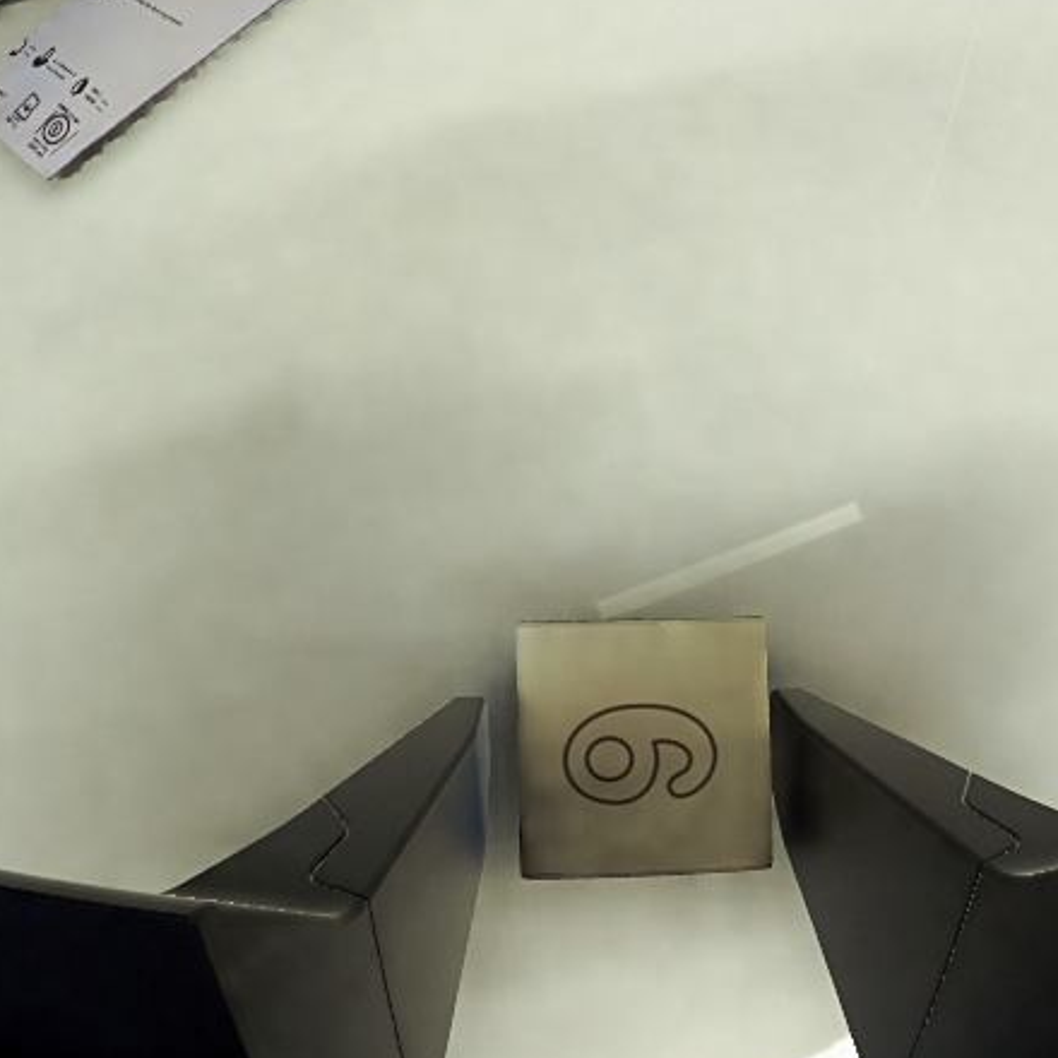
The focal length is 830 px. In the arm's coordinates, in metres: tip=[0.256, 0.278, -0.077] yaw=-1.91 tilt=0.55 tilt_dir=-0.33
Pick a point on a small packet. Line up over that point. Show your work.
Small packet: pixel (90, 92)
Where the gripper would land: (621, 731)
Offset right in the picture ≈ -0.116 m
Offset up in the picture ≈ 0.137 m
Picture right, in the arm's axes = (cos(yaw), sin(yaw)) = (cos(-1.91), sin(-1.91)) = (-0.333, -0.943)
Picture up, in the arm's axes = (-sin(yaw), cos(yaw)) = (0.943, -0.333)
Move = offset right × picture right + offset up × picture up = -0.116 × (-0.333, -0.943) + 0.137 × (0.943, -0.333) = (0.168, 0.064) m
Target = tip + move = (0.256, 0.278) + (0.168, 0.064) = (0.424, 0.342) m
Length of the move = √(0.168² + 0.064²) = 0.180 m
Lined up to begin with (within 0.02 m)? 0.180 ≥ 0.02, so no
